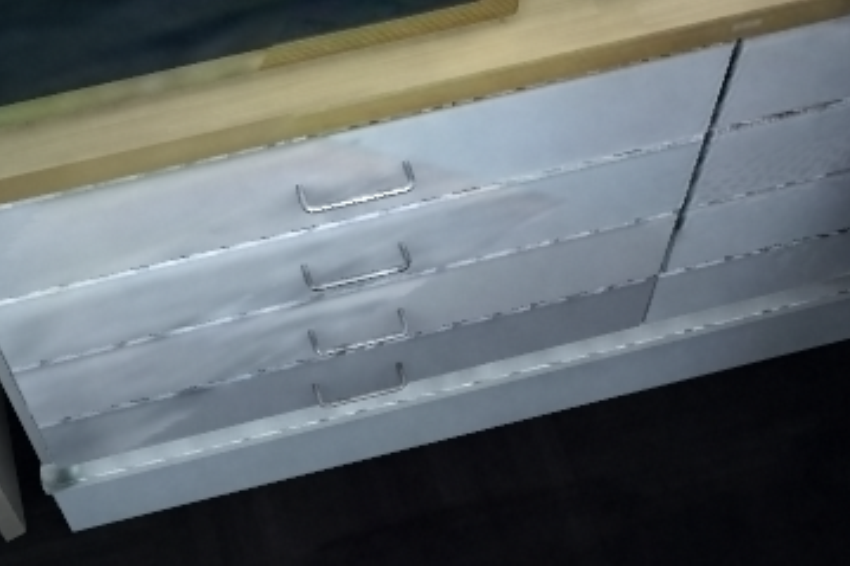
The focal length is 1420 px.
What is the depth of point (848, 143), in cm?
156.5
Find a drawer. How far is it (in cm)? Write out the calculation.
Position in the image: (541, 320)
Opposite edges: (47, 449), (646, 303)
Span in pixels = sqrt((646 - 47)**2 + (449 - 303)**2) = 617 px
Real span ~ 76.4 cm
Depth = focal length * real span / span in pixels = 1420 * 76.4 / 617 = 175.8 cm
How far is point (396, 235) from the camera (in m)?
1.499
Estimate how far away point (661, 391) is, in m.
2.033
